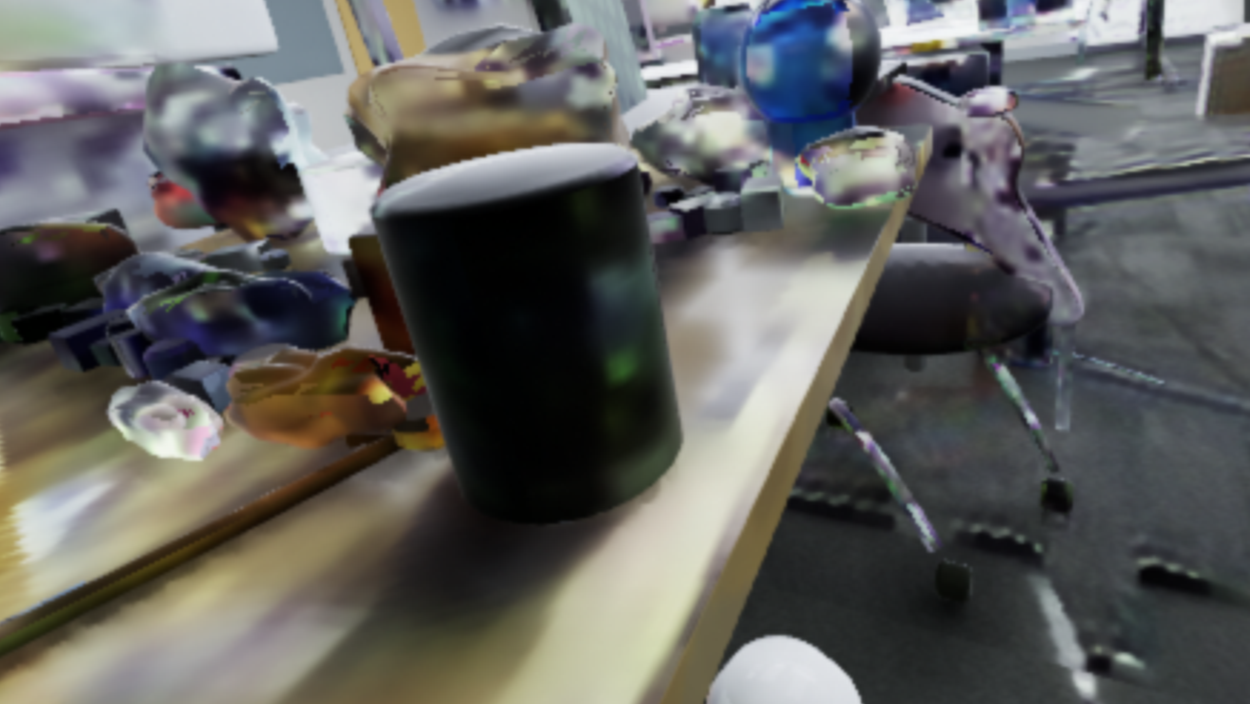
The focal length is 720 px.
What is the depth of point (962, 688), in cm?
100.0
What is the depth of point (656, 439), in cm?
21.3
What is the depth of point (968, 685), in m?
1.003
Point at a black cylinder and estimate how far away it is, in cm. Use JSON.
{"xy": [513, 387], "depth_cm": 18.8}
